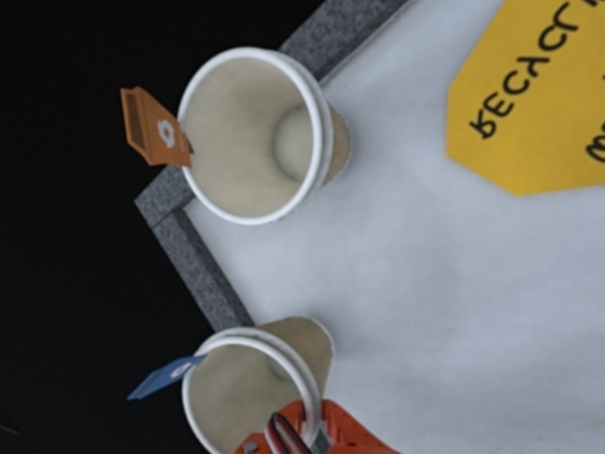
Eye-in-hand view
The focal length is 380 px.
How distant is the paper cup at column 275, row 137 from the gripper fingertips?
Around 6.9 inches
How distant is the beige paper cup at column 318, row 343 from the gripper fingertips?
Around 1.9 inches
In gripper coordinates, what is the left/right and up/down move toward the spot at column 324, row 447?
1.2 inches to the right / 4.0 inches down
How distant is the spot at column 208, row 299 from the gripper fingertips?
Around 5.9 inches
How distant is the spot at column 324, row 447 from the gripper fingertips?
Around 5.8 inches
